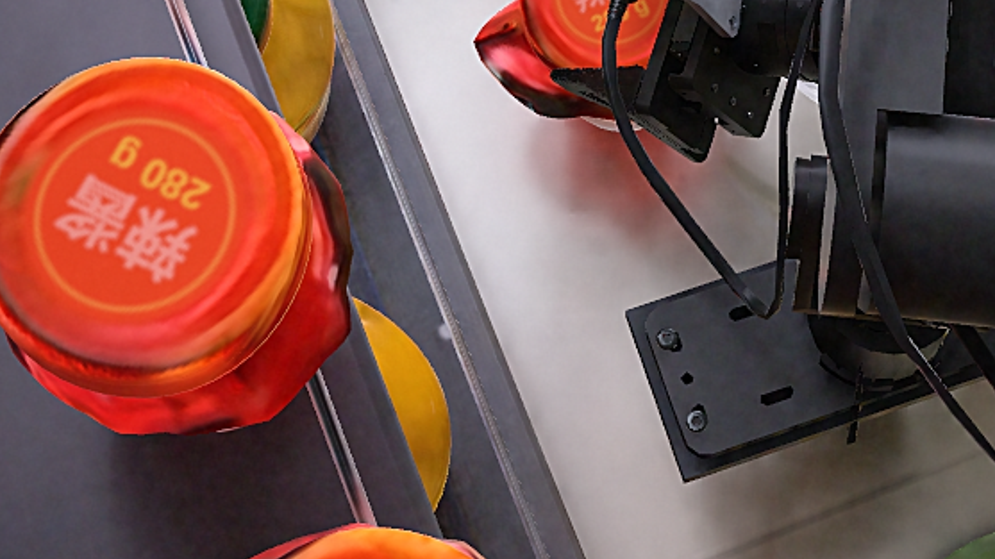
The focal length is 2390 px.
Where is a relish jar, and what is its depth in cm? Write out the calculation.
Location: (186, 261)
Edges: (13, 118), (307, 383)
Apparent span = √((307 - 13)² + (383 - 118)²) = 396 px
True span ≈ 10.3 cm
Distance = focal length · true span / apparent span = 2390 · 10.3 / 396 = 62.2 cm
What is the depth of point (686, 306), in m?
1.069
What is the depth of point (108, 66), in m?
0.621
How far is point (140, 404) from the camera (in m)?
0.621
